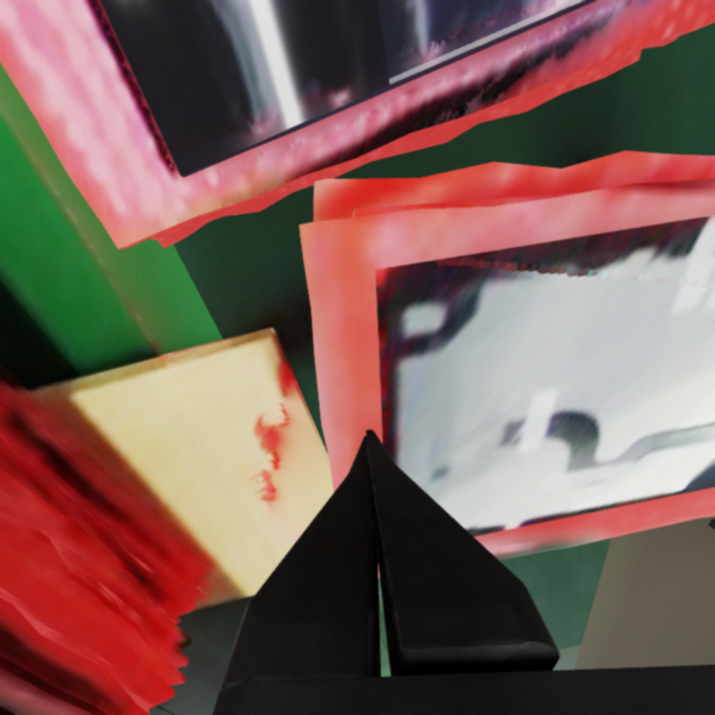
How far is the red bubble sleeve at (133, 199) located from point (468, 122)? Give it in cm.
17.5
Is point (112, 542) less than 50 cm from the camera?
yes
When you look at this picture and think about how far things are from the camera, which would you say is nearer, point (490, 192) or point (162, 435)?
point (490, 192)
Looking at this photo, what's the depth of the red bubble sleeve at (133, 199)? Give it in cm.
9.6
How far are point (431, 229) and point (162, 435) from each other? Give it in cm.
28.1
